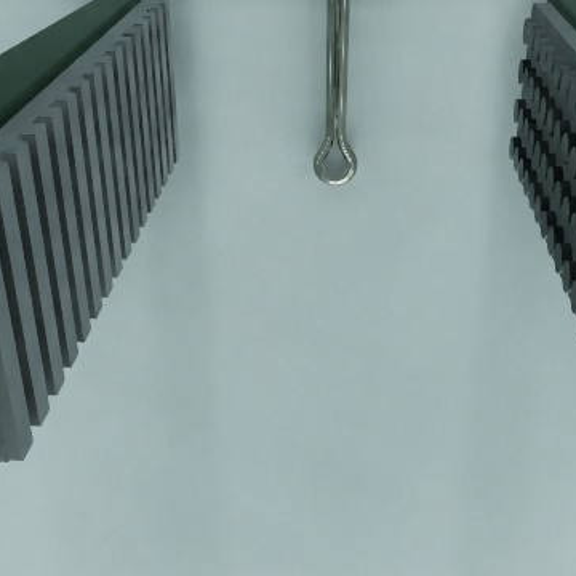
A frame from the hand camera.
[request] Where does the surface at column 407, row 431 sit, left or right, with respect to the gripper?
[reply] Right, no doubt.
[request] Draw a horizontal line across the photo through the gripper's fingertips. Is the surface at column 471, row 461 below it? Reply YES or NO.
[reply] YES.
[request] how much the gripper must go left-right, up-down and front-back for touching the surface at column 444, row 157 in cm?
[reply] It's 1.6 cm right, 1.6 cm down and 1.5 cm forward.
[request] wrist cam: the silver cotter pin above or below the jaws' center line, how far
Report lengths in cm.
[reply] Roughly 0.5 cm up.
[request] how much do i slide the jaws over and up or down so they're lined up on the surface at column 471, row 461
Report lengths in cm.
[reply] Just 2.5 cm right and 7.6 cm down.
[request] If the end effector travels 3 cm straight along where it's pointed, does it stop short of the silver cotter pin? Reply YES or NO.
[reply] NO
